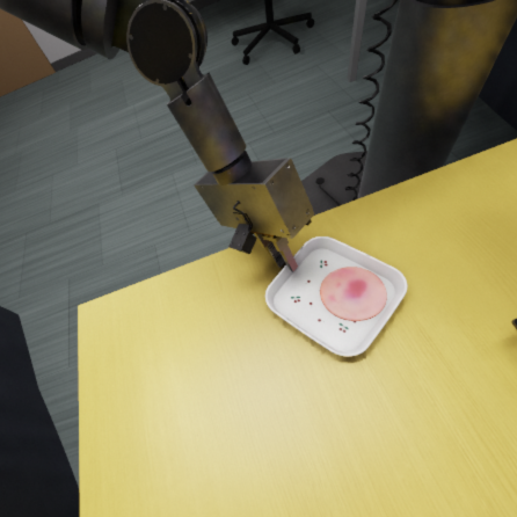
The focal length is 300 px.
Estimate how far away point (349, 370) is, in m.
0.369
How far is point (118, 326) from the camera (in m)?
0.483
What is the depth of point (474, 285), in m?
0.383
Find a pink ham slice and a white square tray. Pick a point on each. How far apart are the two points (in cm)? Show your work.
Pink ham slice: at (352, 303), depth ~ 40.3 cm
White square tray: at (298, 307), depth ~ 42.2 cm
Gap across the image ~ 6.9 cm
Depth gap = 42.2 - 40.3 = 1.9 cm
Distance = sqrt(gap across the image**2 + depth gap**2) = sqrt(6.9**2 + 1.9**2) = 7.2 cm
